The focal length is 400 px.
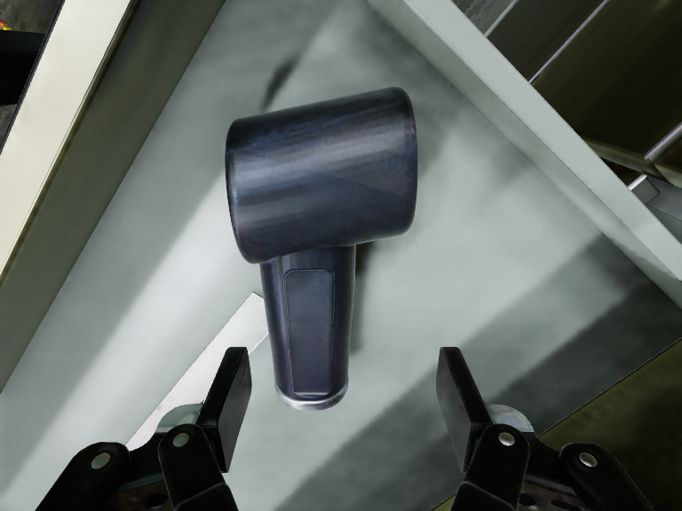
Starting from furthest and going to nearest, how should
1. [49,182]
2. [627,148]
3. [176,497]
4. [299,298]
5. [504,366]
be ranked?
[504,366] > [627,148] > [299,298] > [49,182] > [176,497]

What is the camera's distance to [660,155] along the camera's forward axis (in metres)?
0.22

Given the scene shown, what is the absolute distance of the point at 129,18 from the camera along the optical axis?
11.4cm

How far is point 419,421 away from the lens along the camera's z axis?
294 millimetres

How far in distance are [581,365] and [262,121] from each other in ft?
0.85

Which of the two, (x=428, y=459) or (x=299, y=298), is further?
(x=428, y=459)

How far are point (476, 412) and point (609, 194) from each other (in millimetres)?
100

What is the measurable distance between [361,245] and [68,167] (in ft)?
0.47

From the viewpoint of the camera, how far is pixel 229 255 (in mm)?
231

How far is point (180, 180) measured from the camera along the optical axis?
0.21 metres

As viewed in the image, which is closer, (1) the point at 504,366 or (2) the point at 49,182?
(2) the point at 49,182

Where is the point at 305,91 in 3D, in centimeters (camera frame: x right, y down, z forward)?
(-1.7, -7.9, 19.1)

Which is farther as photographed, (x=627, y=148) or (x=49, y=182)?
(x=627, y=148)

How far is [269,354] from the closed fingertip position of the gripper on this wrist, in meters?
0.12

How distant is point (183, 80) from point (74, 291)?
146mm

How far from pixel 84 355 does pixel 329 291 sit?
0.19m

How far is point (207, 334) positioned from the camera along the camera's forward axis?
256mm

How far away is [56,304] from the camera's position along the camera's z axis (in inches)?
9.64

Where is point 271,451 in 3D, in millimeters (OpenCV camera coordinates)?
(-54, 152, 307)

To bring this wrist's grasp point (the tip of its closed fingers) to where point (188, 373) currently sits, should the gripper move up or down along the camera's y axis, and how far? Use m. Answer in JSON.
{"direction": "down", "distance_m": 0.041}

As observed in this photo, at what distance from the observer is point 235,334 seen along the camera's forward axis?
25.3 centimetres

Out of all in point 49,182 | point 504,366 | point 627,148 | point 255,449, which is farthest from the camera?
point 255,449

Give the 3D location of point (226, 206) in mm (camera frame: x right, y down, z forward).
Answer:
(-63, -27, 217)

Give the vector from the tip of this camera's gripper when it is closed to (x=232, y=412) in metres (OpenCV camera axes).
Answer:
(-0.036, 0.013, -0.031)

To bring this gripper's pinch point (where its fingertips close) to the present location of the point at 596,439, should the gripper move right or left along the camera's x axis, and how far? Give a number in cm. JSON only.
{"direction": "right", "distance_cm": 10.2}

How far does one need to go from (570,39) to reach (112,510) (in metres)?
0.50

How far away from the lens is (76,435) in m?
0.30
